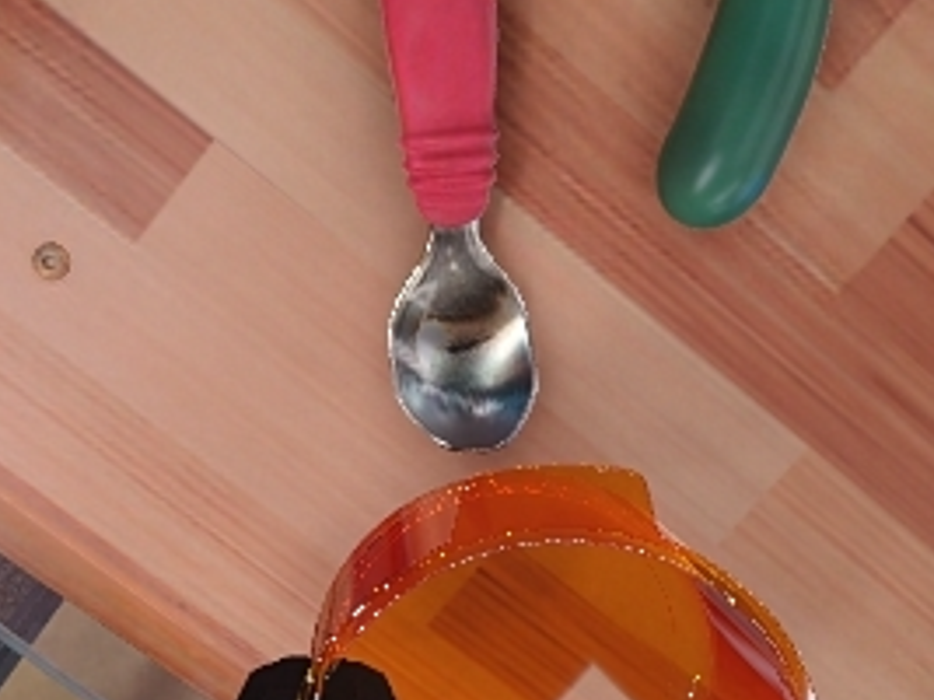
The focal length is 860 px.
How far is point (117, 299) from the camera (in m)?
0.192
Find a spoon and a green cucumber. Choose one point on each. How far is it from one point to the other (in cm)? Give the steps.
Spoon: at (439, 8), depth ≈ 16.2 cm
Green cucumber: at (774, 50), depth ≈ 16.1 cm
Difference across the image ≈ 6.3 cm
Depth difference = 16.2 − 16.1 = 0.1 cm
Distance = √(difference across the image² + depth difference²) = √(6.3² + 0.1²) = 6.3 cm
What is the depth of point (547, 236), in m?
0.189
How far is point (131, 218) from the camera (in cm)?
18.8
